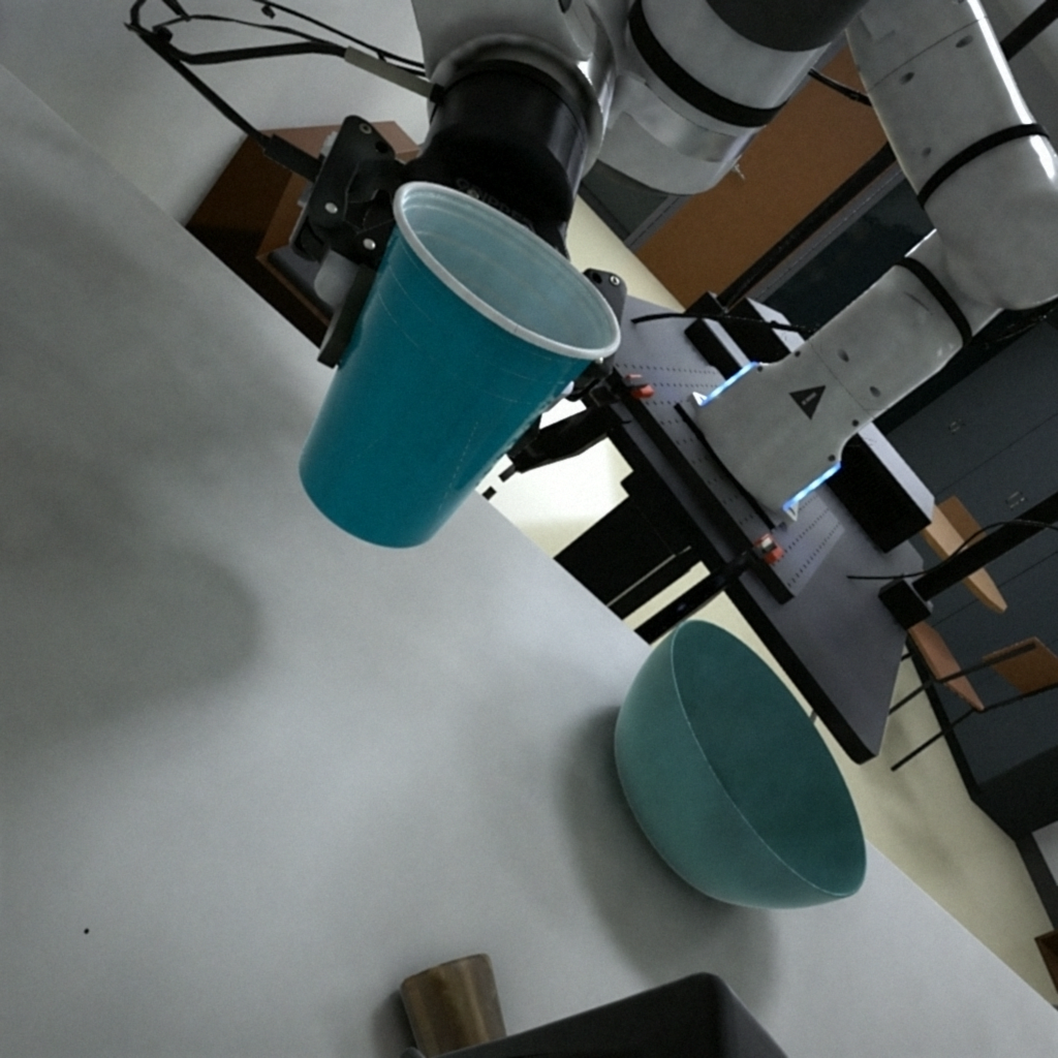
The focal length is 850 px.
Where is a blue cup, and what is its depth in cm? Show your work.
Position in the image: (438, 259)
Endpoints: (405, 548), (523, 226)
Size in pixels = √((523 - 405)² + (548 - 226)²) = 343 px
Actual size ≈ 13.6 cm
Depth = focal length · actual size / size in pixels = 850 · 13.6 / 343 = 33.7 cm
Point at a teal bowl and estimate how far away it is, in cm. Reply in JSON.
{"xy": [795, 818], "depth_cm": 53.2}
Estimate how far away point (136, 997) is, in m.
0.236
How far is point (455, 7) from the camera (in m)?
0.371
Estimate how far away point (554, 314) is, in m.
0.338
